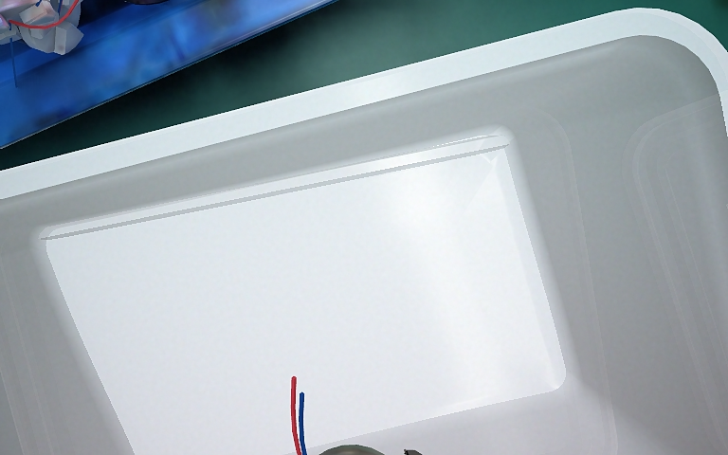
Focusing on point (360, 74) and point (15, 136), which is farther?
point (360, 74)

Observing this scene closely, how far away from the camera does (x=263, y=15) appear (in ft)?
0.584

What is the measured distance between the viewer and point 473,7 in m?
0.209

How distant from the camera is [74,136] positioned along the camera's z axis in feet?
0.688

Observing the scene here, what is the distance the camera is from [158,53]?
17.8 cm

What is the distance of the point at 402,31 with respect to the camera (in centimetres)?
20.9

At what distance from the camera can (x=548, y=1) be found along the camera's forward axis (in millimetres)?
209

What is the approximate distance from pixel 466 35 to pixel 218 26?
0.076 meters

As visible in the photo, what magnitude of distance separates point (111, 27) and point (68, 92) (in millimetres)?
22

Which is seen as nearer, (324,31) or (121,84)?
(121,84)

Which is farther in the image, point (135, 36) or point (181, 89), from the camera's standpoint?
point (181, 89)

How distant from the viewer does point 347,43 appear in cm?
20.9

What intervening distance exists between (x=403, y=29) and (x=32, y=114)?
0.350 feet

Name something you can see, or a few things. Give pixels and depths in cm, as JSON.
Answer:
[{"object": "small wired component", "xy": [298, 448], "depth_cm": 9.8}]

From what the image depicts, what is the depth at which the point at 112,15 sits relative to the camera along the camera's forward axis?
0.648 feet

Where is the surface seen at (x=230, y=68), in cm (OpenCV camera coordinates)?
(-4.0, -4.8, 20.9)

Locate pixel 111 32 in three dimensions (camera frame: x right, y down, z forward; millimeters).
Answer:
(-66, -51, 181)
